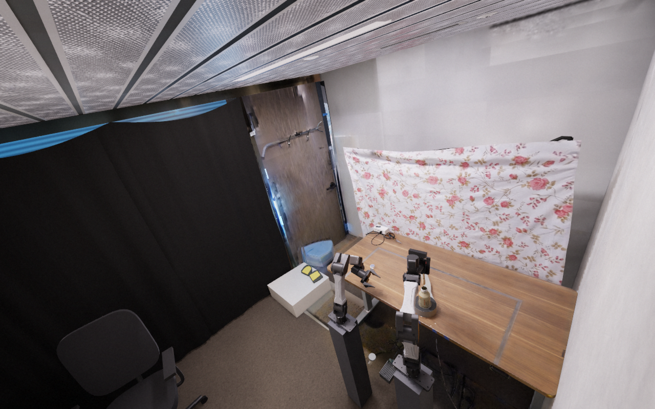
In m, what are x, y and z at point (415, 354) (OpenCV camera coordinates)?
(0.409, 0.700, 1.135)

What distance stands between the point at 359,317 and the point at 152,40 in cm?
265.7

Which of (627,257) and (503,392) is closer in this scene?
(627,257)

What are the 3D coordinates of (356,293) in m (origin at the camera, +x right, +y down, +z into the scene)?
(0.345, 1.066, 2.908)

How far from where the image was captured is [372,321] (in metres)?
2.53

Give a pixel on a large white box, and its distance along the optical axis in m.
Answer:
(296,290), 2.890 m

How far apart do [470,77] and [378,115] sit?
3.123ft

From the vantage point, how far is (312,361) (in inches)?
89.86

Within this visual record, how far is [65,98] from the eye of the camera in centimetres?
101.3

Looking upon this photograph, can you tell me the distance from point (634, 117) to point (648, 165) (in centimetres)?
113.8

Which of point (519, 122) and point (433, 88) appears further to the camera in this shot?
point (433, 88)

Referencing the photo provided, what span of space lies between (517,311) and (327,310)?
183.3 centimetres

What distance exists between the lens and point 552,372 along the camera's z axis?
113.4 centimetres

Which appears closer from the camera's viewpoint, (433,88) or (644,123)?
(644,123)

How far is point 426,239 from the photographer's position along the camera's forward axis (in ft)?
6.98

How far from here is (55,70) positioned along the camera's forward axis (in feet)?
2.05

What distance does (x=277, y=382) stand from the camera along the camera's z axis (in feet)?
7.15

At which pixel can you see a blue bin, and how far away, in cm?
(323, 253), 304.7 cm

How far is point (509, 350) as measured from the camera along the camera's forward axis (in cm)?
124.9
